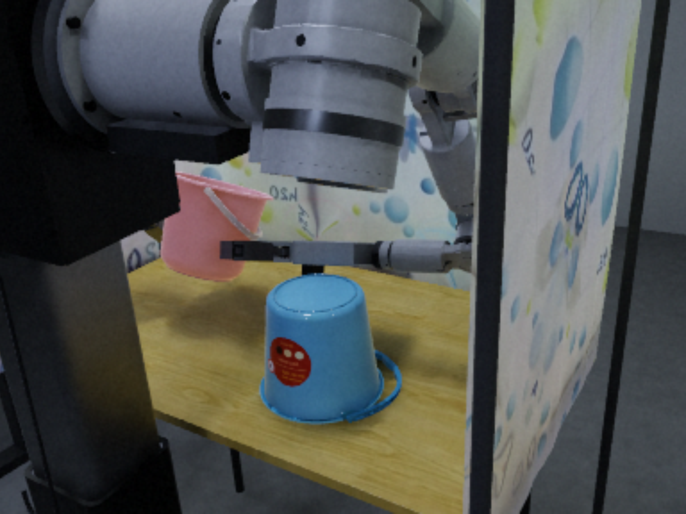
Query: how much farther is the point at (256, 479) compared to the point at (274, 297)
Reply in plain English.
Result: My estimate is 95.9 centimetres.
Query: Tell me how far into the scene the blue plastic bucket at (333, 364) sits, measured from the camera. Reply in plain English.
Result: Somewhere near 102.1 centimetres.
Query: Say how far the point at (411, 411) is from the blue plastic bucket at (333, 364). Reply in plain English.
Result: Looks like 14.8 centimetres.
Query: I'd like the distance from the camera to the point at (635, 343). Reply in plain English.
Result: About 258.7 centimetres from the camera.
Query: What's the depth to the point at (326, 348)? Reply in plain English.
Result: 101.1 centimetres, roughly.
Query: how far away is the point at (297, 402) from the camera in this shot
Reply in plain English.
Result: Approximately 104.2 centimetres.
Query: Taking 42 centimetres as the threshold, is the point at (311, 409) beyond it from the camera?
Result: yep
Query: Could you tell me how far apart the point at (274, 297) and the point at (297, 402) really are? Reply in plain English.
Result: They're about 16.3 centimetres apart.
